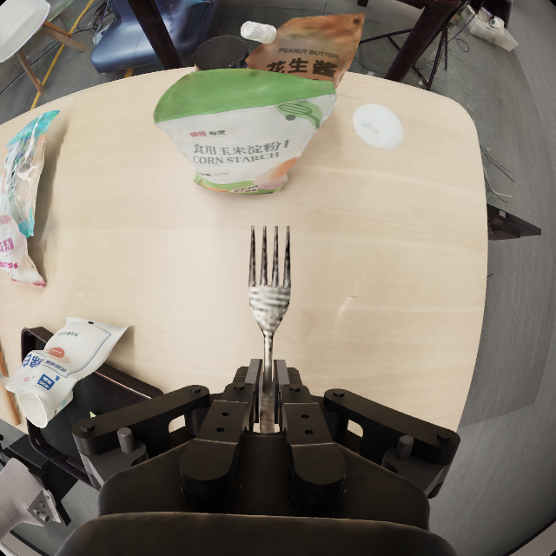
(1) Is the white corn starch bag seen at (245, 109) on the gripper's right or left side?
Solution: left
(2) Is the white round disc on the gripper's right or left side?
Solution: right
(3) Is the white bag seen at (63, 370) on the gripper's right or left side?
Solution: left
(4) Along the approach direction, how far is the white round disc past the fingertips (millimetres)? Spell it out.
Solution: one hundred eighty-four millimetres
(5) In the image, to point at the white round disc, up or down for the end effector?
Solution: up
